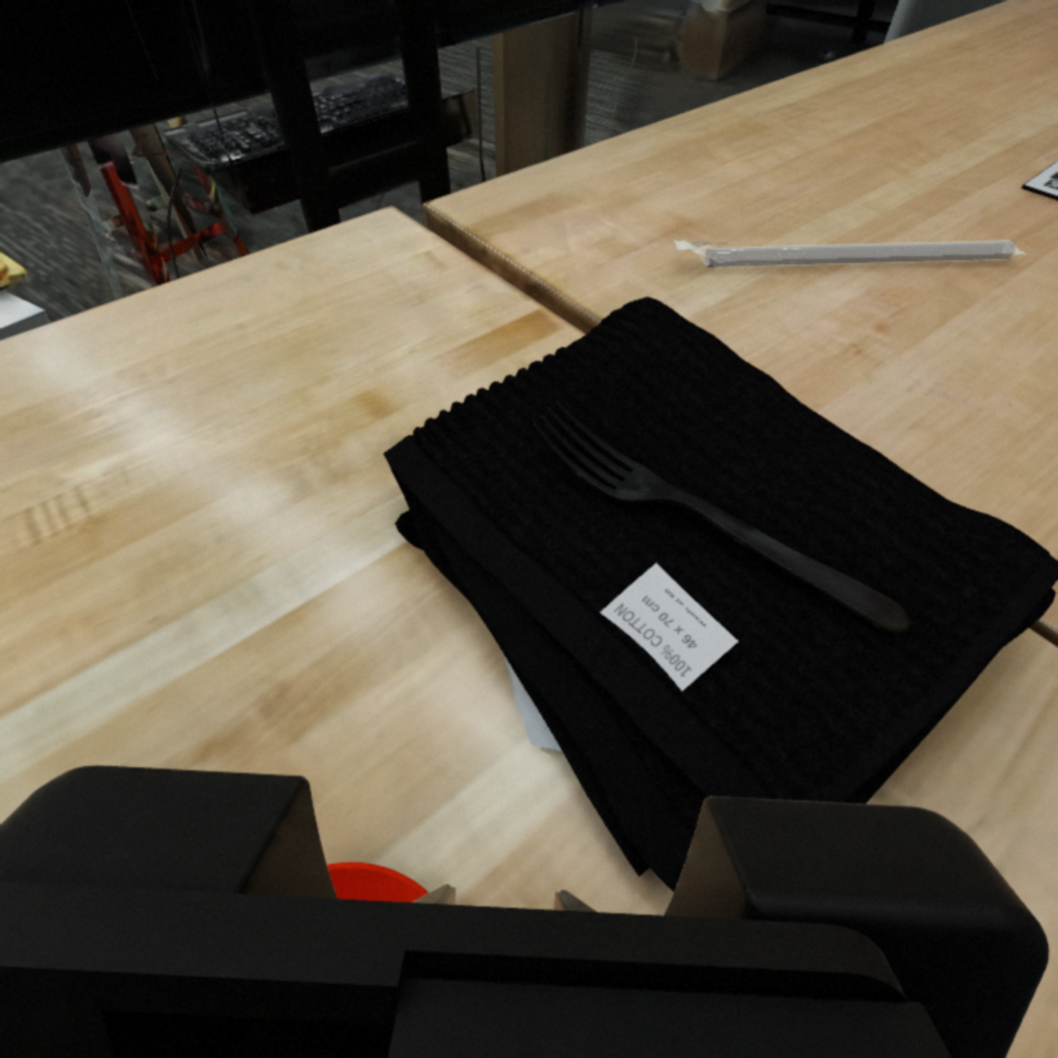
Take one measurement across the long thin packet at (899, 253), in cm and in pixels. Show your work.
Real size: about 22.7 cm
Edge pixels: (697, 253), (1026, 253)
Size in the image = 1026 - 697 = 329 px
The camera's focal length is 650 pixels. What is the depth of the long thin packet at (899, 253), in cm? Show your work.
Distance = focal length * real size / size in the image = 650 * 22.7 / 329 = 44.8 cm
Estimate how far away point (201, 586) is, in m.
0.283
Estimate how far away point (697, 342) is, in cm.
30.7
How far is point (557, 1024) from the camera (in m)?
0.034
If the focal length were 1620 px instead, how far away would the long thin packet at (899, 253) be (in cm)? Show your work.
Distance = focal length * real size / size in the image = 1620 * 22.7 / 329 = 111.8 cm
